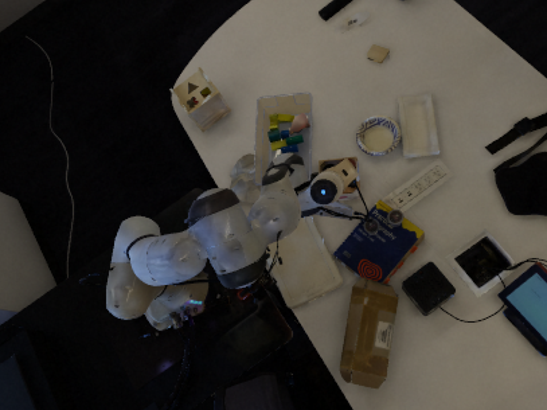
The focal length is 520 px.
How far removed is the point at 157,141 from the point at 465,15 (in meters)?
1.755

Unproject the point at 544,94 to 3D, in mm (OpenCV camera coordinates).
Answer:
(913, -371, 1711)

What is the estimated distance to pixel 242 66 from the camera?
204.7 centimetres

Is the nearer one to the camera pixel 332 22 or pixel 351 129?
pixel 351 129

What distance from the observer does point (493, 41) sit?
1.817 meters

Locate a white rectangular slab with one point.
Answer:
(418, 112)

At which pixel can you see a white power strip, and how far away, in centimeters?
(430, 182), 171.4 centimeters

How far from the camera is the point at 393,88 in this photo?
73.14 inches

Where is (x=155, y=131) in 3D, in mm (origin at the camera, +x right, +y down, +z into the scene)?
(-670, -419, 2970)

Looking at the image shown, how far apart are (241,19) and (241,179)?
28.50 inches

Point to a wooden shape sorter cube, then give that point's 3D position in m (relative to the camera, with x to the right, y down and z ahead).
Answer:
[187, 90], at (-0.314, -0.418, 1.916)

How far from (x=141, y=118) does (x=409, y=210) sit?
73.11 inches

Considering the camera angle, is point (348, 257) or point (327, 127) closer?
point (348, 257)

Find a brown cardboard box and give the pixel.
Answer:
(382, 305)

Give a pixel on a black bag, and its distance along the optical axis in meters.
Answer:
(543,191), 1.566 meters

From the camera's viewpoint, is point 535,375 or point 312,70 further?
point 312,70

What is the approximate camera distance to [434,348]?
5.100 ft

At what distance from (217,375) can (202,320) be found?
170 mm

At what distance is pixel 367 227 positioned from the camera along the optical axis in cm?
162.9

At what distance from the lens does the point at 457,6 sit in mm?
1895

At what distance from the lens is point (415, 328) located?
1586 millimetres

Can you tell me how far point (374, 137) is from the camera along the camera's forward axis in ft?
5.952
